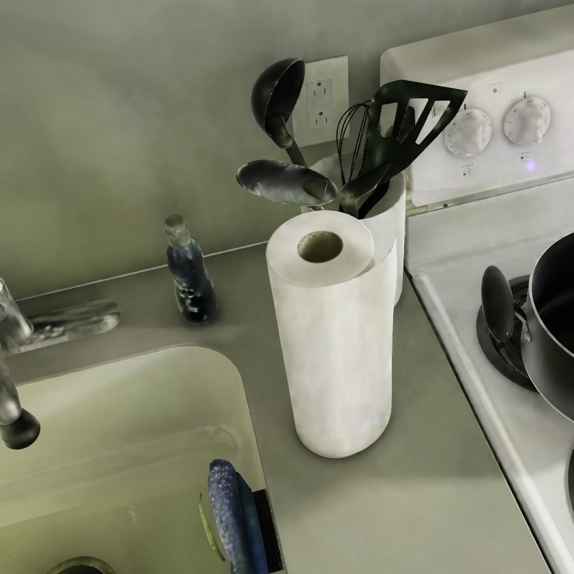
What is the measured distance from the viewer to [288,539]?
0.730 m

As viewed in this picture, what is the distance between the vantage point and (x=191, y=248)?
84.5 cm

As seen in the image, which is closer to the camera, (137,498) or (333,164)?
(333,164)

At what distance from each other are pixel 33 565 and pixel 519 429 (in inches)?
24.94

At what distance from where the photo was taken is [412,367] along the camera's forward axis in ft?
2.787

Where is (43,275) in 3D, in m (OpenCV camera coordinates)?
(-0.327, -0.016, 0.967)

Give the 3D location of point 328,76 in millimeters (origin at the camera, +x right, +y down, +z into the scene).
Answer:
(49, -251, 833)

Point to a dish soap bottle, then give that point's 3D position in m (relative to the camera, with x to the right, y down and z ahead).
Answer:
(185, 256), at (-0.119, -0.037, 0.840)

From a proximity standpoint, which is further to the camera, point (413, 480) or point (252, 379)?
point (252, 379)

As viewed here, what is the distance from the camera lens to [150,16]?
0.738 metres

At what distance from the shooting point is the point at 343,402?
0.697 meters

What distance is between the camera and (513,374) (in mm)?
835

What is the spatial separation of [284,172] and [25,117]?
313 millimetres

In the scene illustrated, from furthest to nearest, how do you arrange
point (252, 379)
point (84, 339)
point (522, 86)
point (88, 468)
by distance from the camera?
point (88, 468)
point (84, 339)
point (252, 379)
point (522, 86)

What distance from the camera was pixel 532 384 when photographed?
2.701 feet

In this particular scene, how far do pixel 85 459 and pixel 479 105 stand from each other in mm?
708

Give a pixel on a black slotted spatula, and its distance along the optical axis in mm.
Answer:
(392, 158), 764 mm

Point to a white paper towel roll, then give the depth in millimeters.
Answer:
(320,271), 580 millimeters

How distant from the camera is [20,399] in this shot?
916 mm

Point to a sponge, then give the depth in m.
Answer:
[238, 496], 0.796 m

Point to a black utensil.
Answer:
(314, 190)

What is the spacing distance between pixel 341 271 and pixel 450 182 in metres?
0.324
